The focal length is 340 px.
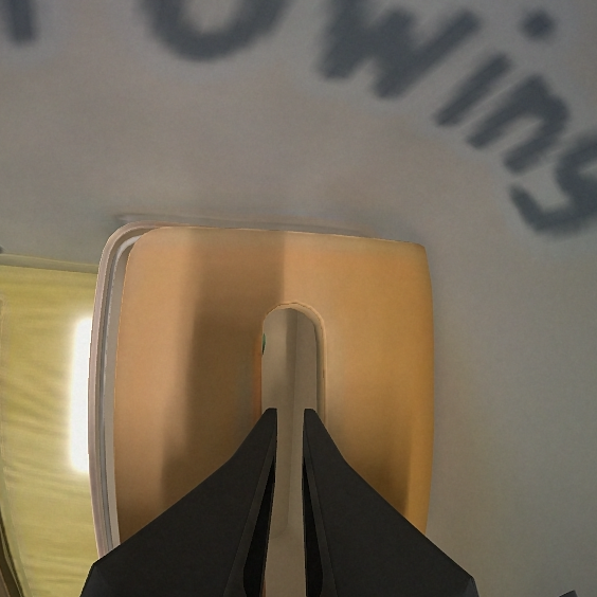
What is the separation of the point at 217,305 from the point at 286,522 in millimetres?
182

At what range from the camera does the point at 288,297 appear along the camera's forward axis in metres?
0.109

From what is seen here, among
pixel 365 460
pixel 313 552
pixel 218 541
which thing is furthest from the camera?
pixel 365 460

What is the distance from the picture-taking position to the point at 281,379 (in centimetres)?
21.6

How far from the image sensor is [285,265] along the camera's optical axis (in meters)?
0.111

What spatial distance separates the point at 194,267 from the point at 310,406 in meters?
0.127

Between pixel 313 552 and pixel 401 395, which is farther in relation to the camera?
pixel 401 395

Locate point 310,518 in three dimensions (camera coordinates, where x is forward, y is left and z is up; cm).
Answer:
(8.0, -0.4, -6.0)

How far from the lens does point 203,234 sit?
107mm

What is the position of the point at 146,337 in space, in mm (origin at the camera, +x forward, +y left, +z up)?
(96, 46, -12)

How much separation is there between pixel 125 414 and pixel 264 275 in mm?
62

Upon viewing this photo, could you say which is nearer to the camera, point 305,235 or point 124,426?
point 124,426

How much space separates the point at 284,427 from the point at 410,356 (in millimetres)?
125

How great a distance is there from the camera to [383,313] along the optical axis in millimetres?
116

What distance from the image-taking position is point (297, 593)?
135 mm

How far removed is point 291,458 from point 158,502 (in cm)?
13.8

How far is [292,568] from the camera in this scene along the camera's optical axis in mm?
160

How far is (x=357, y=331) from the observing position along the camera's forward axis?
112 millimetres

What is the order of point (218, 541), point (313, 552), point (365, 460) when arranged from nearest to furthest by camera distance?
point (218, 541)
point (313, 552)
point (365, 460)

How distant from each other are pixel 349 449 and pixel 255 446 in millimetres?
41

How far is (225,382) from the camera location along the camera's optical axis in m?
0.099

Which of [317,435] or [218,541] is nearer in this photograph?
[218,541]

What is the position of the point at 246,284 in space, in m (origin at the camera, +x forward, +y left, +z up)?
(0.107, 0.017, 0.005)
